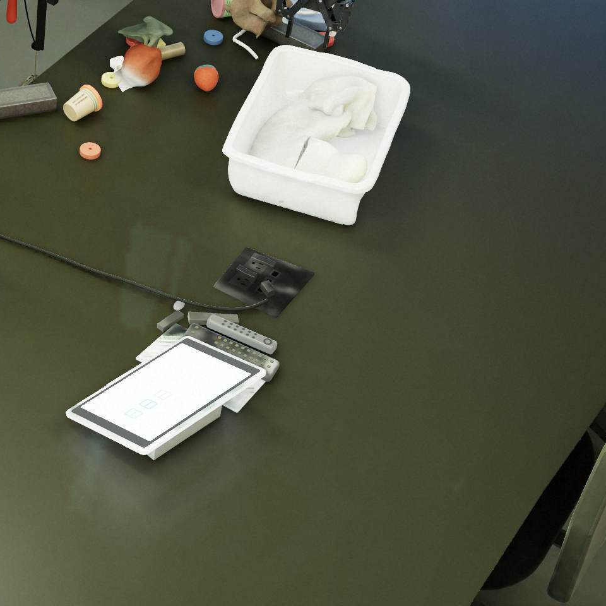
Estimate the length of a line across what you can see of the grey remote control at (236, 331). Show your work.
True size ≈ 12.2 cm
Edge pixels: (207, 319), (275, 349)
Size in the image = √((275 − 207)² + (349 − 319)²) = 74 px
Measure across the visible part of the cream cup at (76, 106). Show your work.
True size ≈ 6.3 cm
Edge pixels: (65, 114), (94, 95)
Size in the image = √((94 − 65)² + (114 − 95)²) = 35 px
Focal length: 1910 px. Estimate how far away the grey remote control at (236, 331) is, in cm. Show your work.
Distance from the camera = focal length × true size ÷ size in the image = 1910 × 12.2 ÷ 74 = 314.9 cm
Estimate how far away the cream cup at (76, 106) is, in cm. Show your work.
Distance from the camera = focal length × true size ÷ size in the image = 1910 × 6.3 ÷ 35 = 343.8 cm
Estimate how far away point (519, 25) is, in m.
3.859
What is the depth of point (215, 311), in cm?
314.5
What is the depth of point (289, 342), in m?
3.113
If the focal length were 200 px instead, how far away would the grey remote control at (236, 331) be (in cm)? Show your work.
Distance from the camera = focal length × true size ÷ size in the image = 200 × 12.2 ÷ 74 = 33.0 cm
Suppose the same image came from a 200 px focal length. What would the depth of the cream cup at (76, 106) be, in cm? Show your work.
Distance from the camera = focal length × true size ÷ size in the image = 200 × 6.3 ÷ 35 = 36.0 cm
